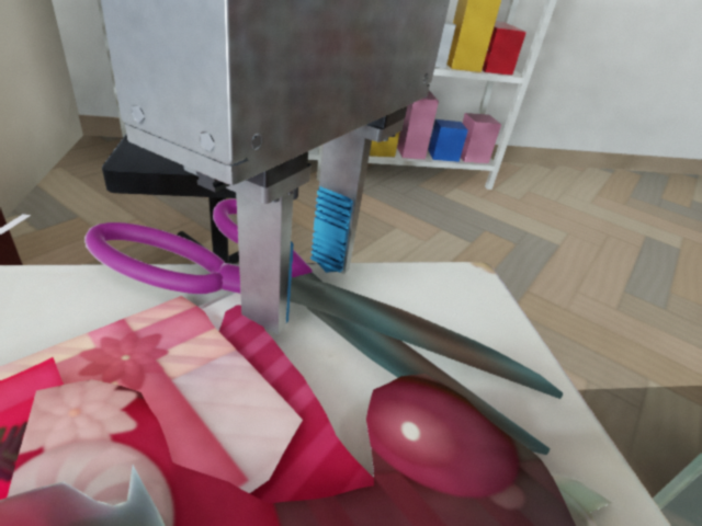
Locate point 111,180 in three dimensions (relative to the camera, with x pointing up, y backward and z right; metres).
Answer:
(0.185, -0.988, -0.535)

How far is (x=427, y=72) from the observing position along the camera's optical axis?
0.697 ft

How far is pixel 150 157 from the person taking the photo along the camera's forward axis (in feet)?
3.441

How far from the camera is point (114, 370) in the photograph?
0.603 feet

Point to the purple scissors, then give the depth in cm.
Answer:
(385,343), 21.6 cm

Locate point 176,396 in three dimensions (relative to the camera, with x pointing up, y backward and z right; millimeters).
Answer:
(-52, -174, -69)

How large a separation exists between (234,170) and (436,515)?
4.69 inches

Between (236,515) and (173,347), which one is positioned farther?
(173,347)

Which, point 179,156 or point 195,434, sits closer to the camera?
point 179,156

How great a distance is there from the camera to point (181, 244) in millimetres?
244

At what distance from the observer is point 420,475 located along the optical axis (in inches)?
5.79

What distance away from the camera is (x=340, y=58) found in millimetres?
142

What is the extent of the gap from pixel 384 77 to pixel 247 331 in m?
0.128

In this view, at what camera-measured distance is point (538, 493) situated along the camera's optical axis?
14.5 centimetres

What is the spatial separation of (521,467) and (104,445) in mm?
140

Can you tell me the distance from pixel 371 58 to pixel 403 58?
0.096 feet

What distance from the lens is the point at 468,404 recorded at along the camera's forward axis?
176 mm

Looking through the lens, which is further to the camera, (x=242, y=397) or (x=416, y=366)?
(x=416, y=366)
